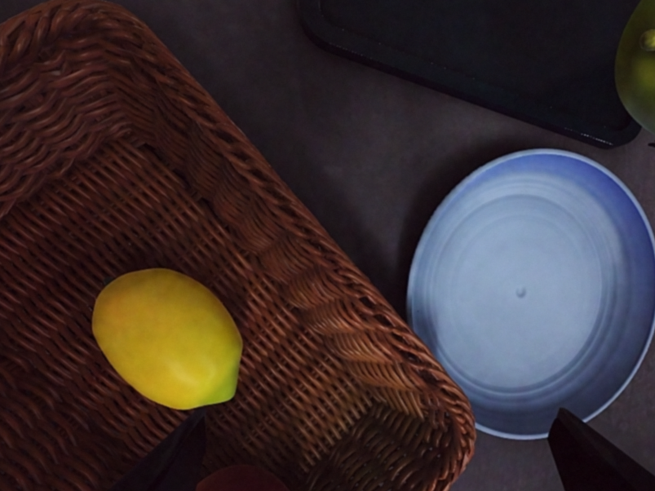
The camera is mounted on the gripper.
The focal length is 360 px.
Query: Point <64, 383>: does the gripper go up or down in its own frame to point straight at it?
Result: down
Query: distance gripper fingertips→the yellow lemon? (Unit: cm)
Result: 11.1
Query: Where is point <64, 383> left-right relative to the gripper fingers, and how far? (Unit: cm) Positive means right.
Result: -16.4
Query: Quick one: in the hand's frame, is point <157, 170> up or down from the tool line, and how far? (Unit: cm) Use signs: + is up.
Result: 3.4
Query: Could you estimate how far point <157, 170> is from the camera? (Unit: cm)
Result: 20.2
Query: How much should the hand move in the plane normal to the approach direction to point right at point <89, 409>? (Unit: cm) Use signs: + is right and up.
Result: (-15.4, -8.6)
